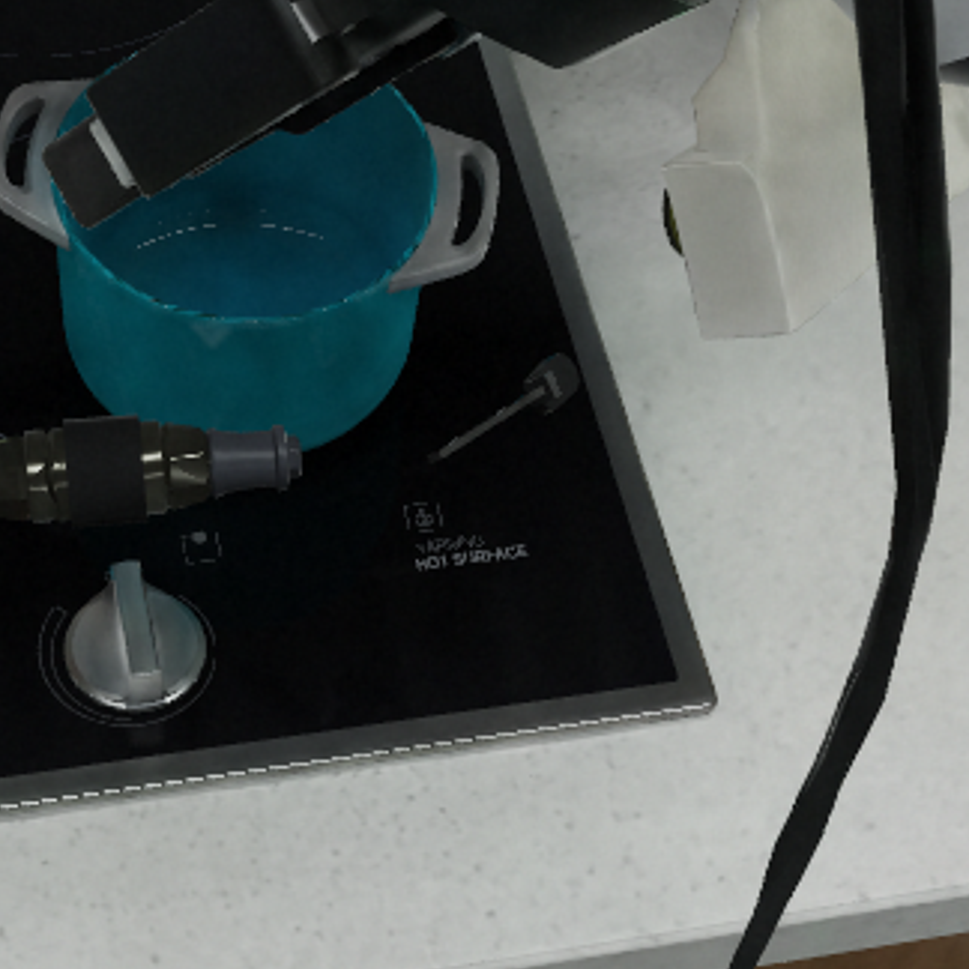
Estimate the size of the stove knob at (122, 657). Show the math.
Real span ≈ 4.0 cm
Edge pixels: (87, 696), (176, 600)
Span in the image = √((176 - 87)² + (696 - 600)²) = 131 px
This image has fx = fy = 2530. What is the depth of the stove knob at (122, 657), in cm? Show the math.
Depth = focal length · real span / span in the image = 2530 · 4.0 / 131 = 77.3 cm
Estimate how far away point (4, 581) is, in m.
0.75
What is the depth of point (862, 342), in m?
0.83
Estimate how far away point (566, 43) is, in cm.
53.4
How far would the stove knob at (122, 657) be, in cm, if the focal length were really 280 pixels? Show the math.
Depth = focal length · real span / span in the image = 280 · 4.0 / 131 = 8.5 cm
